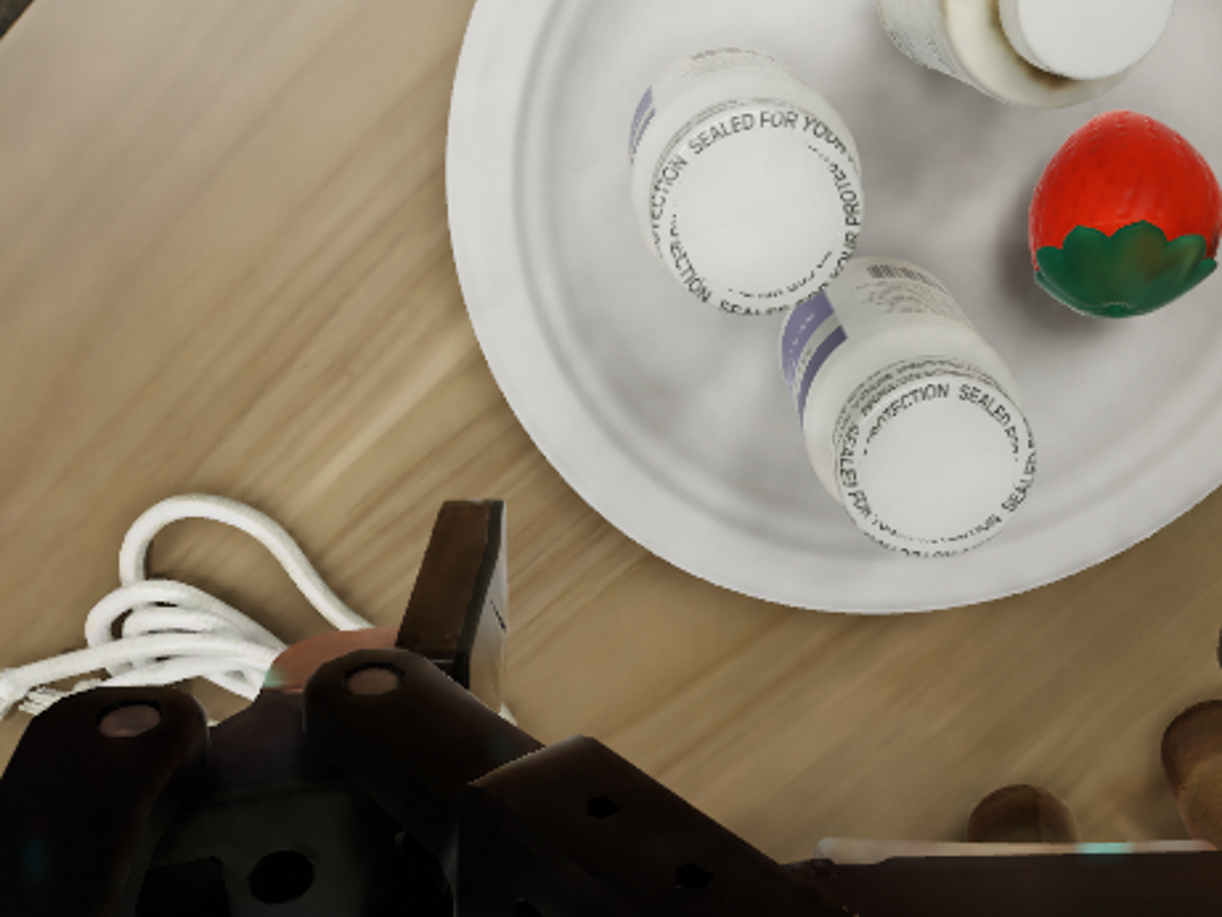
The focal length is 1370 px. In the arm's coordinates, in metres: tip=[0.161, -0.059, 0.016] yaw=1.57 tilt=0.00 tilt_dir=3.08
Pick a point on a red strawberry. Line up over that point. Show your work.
Red strawberry: at (1127, 202)
Going straight down, the gripper lands at: (761, 294)
Gap right in the image ≈ 0.080 m
Gap up in the image ≈ 0.015 m
Image right, in the arm's axes = (cos(yaw), sin(yaw)) = (cos(1.57), sin(1.57)) = (0.001, 1.000)
Image up, in the arm's axes = (-sin(yaw), cos(yaw)) = (-1.000, 0.001)
Move = gap right × image right + gap up × image up = 0.080 × (0.001, 1.000) + 0.015 × (-1.000, 0.001) = (-0.015, 0.080) m
Goal = tip + move = (0.161, -0.059) + (-0.015, 0.080) = (0.146, 0.021) m
Distance to move = √((-0.015)² + 0.080²) = 0.081 m
Lined up already (within 0.02 m)? 0.081 ≥ 0.02, so no
